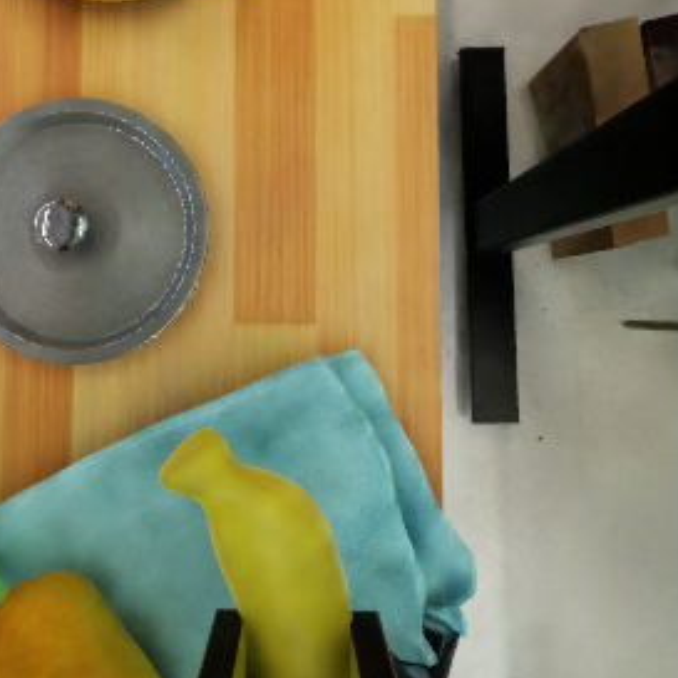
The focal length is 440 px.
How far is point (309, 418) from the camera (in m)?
0.15
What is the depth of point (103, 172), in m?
0.16
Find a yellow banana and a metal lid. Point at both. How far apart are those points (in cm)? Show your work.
Yellow banana: at (274, 579), depth ≈ 8.9 cm
Metal lid: at (80, 274), depth ≈ 15.9 cm
Offset in the image plane ≈ 9.9 cm
Depth offset = 15.9 - 8.9 = 7.0 cm
Straight-line distance = √(offset in the image plane² + depth offset²) = √(9.9² + 7.0²) = 12.1 cm
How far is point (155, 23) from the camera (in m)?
0.17
